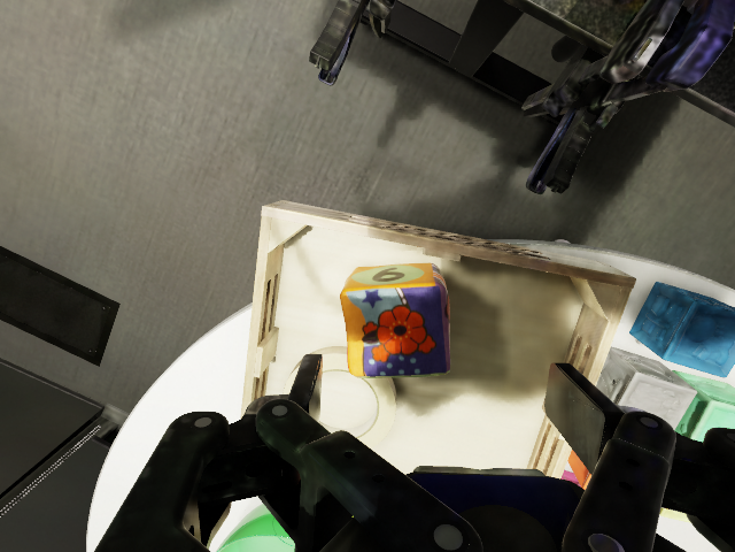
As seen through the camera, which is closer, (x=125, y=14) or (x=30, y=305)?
(x=125, y=14)

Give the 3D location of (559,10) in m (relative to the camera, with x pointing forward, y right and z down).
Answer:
(0.296, 0.138, -0.190)

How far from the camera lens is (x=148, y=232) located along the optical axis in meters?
1.171

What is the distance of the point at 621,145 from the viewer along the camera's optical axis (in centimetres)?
101.1

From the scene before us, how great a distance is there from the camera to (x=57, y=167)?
3.755ft

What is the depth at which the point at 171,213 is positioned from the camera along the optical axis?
115.1 cm

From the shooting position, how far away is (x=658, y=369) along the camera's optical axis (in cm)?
36.5

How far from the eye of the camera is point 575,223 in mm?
1067

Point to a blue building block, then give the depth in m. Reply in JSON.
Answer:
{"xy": [703, 340], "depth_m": 0.328}

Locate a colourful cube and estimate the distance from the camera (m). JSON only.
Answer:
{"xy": [388, 323], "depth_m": 0.313}

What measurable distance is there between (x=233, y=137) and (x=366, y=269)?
875 millimetres

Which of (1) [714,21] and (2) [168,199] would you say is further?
(2) [168,199]

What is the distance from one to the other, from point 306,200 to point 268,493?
41.12 inches

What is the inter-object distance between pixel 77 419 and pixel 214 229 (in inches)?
28.54

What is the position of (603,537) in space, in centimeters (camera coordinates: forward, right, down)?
(6.8, 3.9, 4.3)

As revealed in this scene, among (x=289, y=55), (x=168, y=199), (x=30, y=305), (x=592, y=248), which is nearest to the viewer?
(x=592, y=248)

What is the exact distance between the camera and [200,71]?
3.443 feet

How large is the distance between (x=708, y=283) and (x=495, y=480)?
391mm

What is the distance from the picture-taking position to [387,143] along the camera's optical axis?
105.5 centimetres
